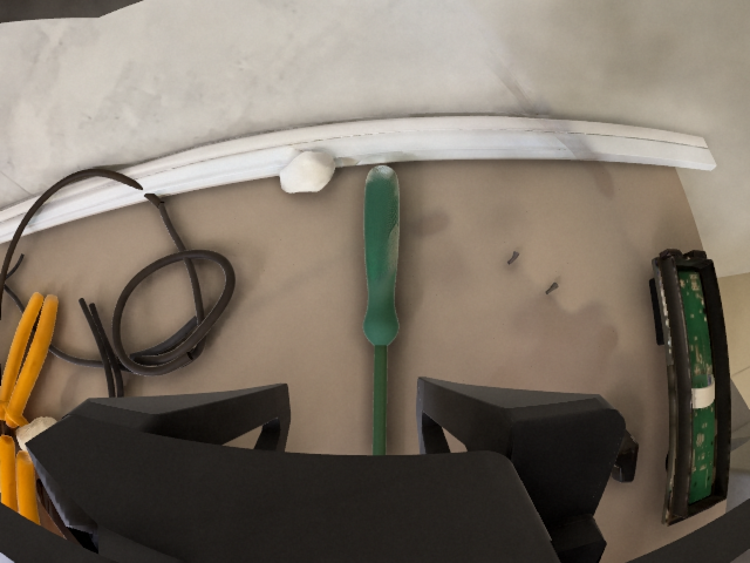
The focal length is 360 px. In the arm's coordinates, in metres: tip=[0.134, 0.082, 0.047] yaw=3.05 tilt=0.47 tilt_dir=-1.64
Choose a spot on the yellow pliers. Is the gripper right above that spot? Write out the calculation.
Yellow pliers: at (14, 406)
Spot straight below the gripper: (362, 394)
Error right in the image ≈ -0.275 m
Error up in the image ≈ -0.041 m
Image right, in the arm's axes = (cos(yaw), sin(yaw)) = (cos(3.05), sin(3.05)) = (-0.996, 0.091)
Image up, in the arm's axes = (-sin(yaw), cos(yaw)) = (-0.091, -0.996)
Move = error right · image right + error up · image up = -0.275 · (-0.996, 0.091) + (-0.041) · (-0.091, -0.996) = (0.278, 0.016) m
New position = tip + move = (0.134, 0.082) + (0.278, 0.016) = (0.412, 0.098) m
Length of the move = √(0.278² + 0.016²) = 0.278 m
Lined up (within 0.02 m)? 0.278 ≥ 0.02, so no
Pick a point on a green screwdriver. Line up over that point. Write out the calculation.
Green screwdriver: at (388, 217)
Spot straight below the gripper: (362, 394)
Error right in the image ≈ 0.015 m
Error up in the image ≈ 0.099 m
Image right, in the arm's axes = (cos(yaw), sin(yaw)) = (cos(3.05), sin(3.05)) = (-0.996, 0.091)
Image up, in the arm's axes = (-sin(yaw), cos(yaw)) = (-0.091, -0.996)
Move = error right · image right + error up · image up = 0.015 · (-0.996, 0.091) + 0.099 · (-0.091, -0.996) = (-0.024, -0.097) m
New position = tip + move = (0.134, 0.082) + (-0.024, -0.097) = (0.110, -0.015) m
Length of the move = √((-0.024)² + (-0.097)²) = 0.100 m
Already lined up (within 0.02 m)? 0.100 ≥ 0.02, so no
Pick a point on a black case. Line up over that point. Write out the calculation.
Black case: at (673, 296)
Spot straight below the gripper: (362, 394)
Error right in the image ≈ 0.204 m
Error up in the image ≈ 0.048 m
Image right, in the arm's axes = (cos(yaw), sin(yaw)) = (cos(3.05), sin(3.05)) = (-0.996, 0.091)
Image up, in the arm's axes = (-sin(yaw), cos(yaw)) = (-0.091, -0.996)
Move = error right · image right + error up · image up = 0.204 · (-0.996, 0.091) + 0.048 · (-0.091, -0.996) = (-0.208, -0.029) m
New position = tip + move = (0.134, 0.082) + (-0.208, -0.029) = (-0.074, 0.053) m
Length of the move = √((-0.208)² + (-0.029)²) = 0.210 m
Already lined up (within 0.02 m)? 0.210 ≥ 0.02, so no
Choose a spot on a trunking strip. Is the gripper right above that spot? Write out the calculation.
Trunking strip: at (206, 151)
Spot straight below the gripper: (362, 394)
Error right in the image ≈ -0.116 m
Error up in the image ≈ 0.162 m
Image right, in the arm's axes = (cos(yaw), sin(yaw)) = (cos(3.05), sin(3.05)) = (-0.996, 0.091)
Image up, in the arm's axes = (-sin(yaw), cos(yaw)) = (-0.091, -0.996)
Move = error right · image right + error up · image up = -0.116 · (-0.996, 0.091) + 0.162 · (-0.091, -0.996) = (0.101, -0.172) m
New position = tip + move = (0.134, 0.082) + (0.101, -0.172) = (0.235, -0.090) m
Length of the move = √(0.101² + (-0.172)²) = 0.199 m
Lined up (within 0.02 m)? 0.199 ≥ 0.02, so no
